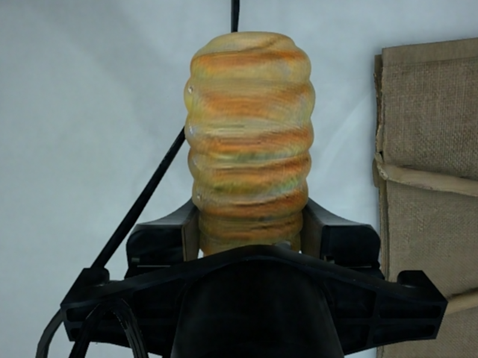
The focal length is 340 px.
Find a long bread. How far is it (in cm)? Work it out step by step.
Location: (247, 108)
Edges: (189, 145), (313, 142)
Size in the image = √((313 − 189)² + (145 − 142)²) = 124 px
Physical size ≈ 6.2 cm
Distance = focal length × physical size ÷ size in the image = 340 × 6.2 ÷ 124 = 17.0 cm
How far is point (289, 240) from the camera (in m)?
0.190
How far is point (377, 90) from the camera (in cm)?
29.5
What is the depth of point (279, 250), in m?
0.124
